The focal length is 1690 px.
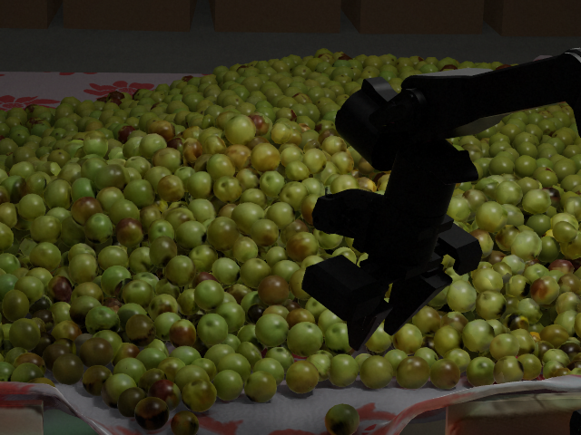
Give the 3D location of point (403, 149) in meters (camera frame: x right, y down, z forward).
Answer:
(0.097, -0.059, 1.451)

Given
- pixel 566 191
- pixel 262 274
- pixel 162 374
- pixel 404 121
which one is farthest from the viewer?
pixel 566 191

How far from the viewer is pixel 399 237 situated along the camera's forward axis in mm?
1465

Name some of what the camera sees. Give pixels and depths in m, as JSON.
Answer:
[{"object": "round fruit", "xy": [338, 418], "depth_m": 1.576}]

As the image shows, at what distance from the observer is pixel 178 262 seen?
179.8cm

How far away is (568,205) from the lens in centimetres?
191.4

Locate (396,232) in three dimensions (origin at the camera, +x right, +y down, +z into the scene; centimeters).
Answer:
(9.2, 1.3, 146.4)

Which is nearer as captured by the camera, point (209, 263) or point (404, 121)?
point (404, 121)

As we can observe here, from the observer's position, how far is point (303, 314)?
173.8 centimetres

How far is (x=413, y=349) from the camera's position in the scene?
1.741m

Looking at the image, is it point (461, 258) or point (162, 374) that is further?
point (162, 374)

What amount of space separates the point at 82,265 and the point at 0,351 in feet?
0.485

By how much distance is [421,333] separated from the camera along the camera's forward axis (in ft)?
5.833

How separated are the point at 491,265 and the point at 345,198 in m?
0.368

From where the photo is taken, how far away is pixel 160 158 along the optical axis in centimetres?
197.8

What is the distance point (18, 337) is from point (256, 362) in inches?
9.57

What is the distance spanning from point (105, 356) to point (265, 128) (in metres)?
0.422

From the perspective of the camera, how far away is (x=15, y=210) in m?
1.926
